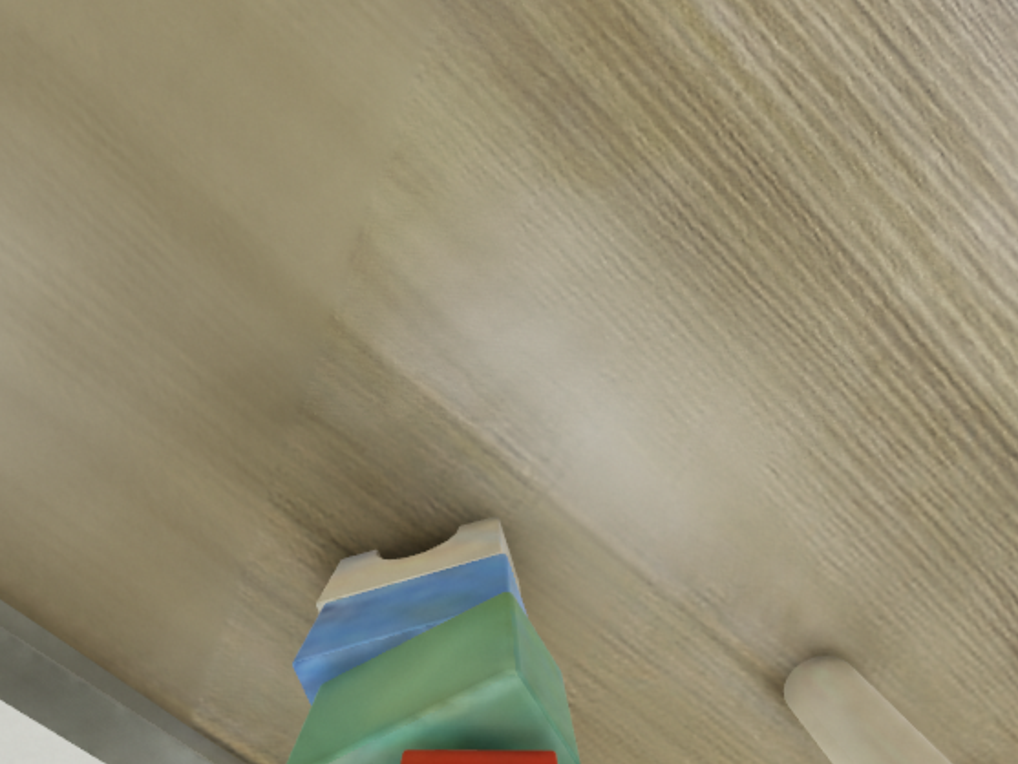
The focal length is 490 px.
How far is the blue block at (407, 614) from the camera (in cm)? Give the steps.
Actual size ~ 6.3 cm
Edges: (292, 664), (511, 571)
Size in pixels = sqrt((511 - 292)**2 + (664 - 571)**2) = 238 px
Depth = focal length * actual size / size in pixels = 490 * 6.3 / 238 = 13.0 cm
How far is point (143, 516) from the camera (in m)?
0.181
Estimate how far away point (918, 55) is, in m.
0.148
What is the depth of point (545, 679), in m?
0.110
